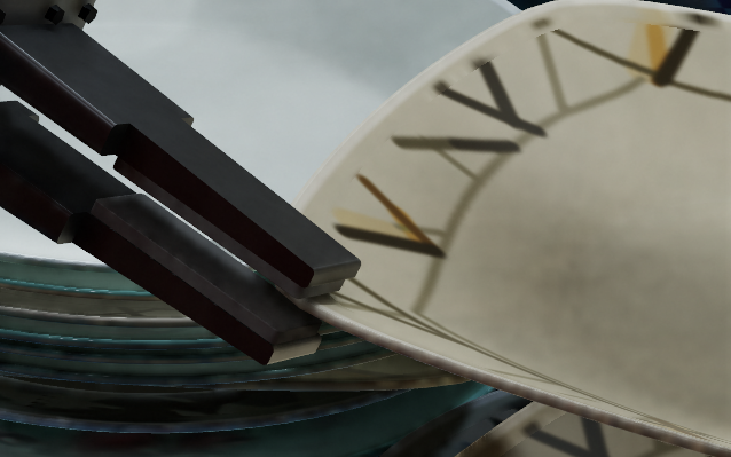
> distance from camera to pixel 477,223?
around 63.6 cm
> distance from camera to pixel 725,357?
around 60.7 cm
> distance from camera to pixel 604,203?
around 66.7 cm
> distance from camera to pixel 644,336?
around 61.2 cm
> distance from camera to pixel 443,304?
around 59.5 cm
> distance from camera to pixel 284,440?
around 74.8 cm
> Pixel 469,289 is how far from the camera?
around 60.8 cm
